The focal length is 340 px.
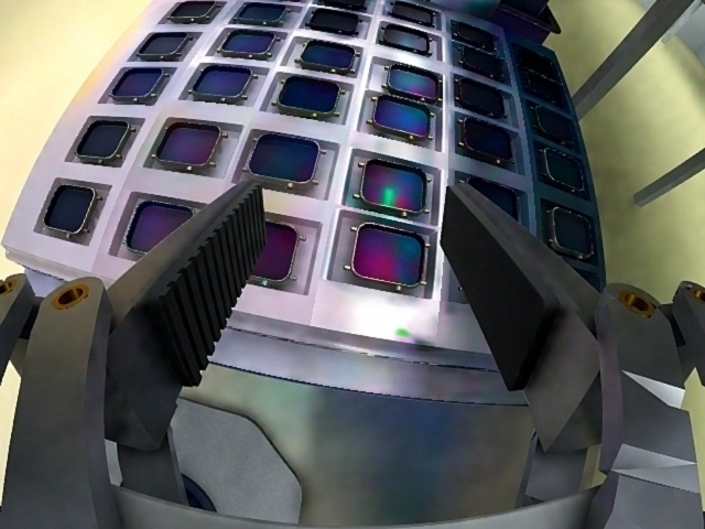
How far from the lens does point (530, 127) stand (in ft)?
0.934

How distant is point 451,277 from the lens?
0.737 ft

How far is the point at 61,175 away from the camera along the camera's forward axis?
0.194m

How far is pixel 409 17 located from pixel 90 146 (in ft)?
1.098

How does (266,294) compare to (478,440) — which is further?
(478,440)

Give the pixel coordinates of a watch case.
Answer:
(394, 252)

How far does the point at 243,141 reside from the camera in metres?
0.223

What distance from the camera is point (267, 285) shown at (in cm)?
19.7

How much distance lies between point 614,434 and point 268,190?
0.218m

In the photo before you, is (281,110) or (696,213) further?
(696,213)

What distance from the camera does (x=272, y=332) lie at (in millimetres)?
203

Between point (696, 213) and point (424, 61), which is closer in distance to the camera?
point (424, 61)

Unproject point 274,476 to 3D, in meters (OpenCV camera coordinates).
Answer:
(-0.137, 0.374, 0.508)

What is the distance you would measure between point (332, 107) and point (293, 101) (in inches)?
1.21

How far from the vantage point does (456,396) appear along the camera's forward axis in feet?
0.796

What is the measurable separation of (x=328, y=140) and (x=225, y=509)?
623 millimetres

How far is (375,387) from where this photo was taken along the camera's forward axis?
23.7cm

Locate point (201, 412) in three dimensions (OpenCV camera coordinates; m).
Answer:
(-0.269, 0.263, 0.522)
